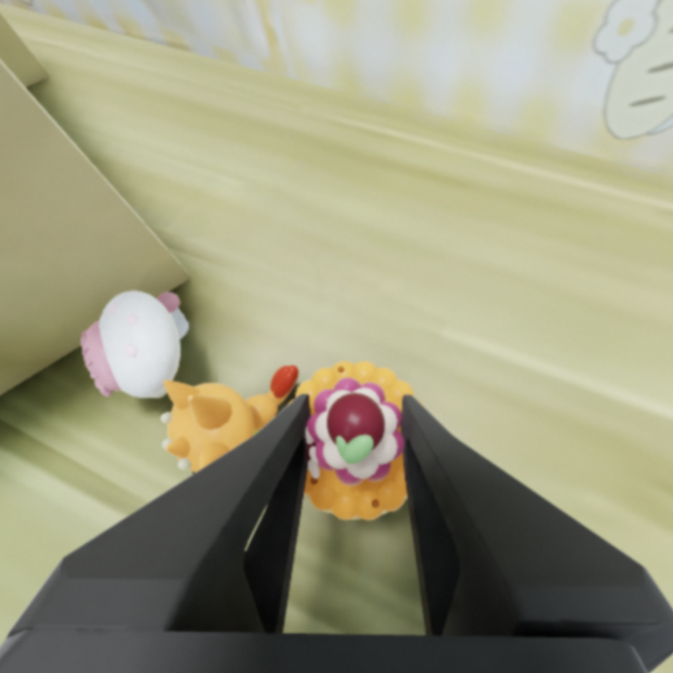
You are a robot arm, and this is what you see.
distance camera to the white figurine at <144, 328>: 14 cm
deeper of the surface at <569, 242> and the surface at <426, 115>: the surface at <426, 115>
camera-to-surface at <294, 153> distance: 24 cm
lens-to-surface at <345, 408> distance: 9 cm
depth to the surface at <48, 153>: 12 cm
